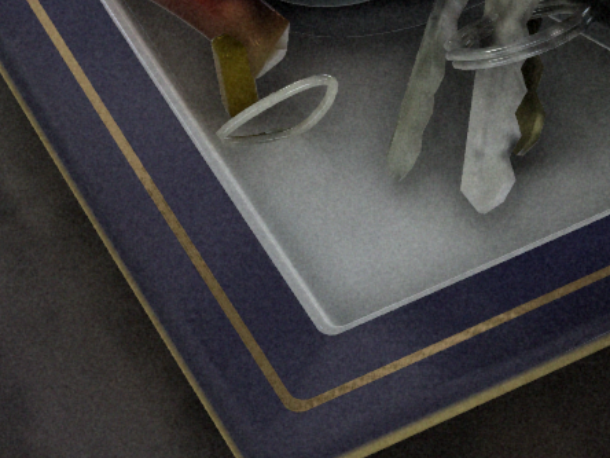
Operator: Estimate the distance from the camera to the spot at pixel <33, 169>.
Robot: ~0.397 metres.
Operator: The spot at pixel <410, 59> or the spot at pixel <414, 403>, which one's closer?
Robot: The spot at pixel <414, 403>.
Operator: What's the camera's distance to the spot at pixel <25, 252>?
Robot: ~0.387 metres.
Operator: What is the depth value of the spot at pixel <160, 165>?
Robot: ~0.362 metres.
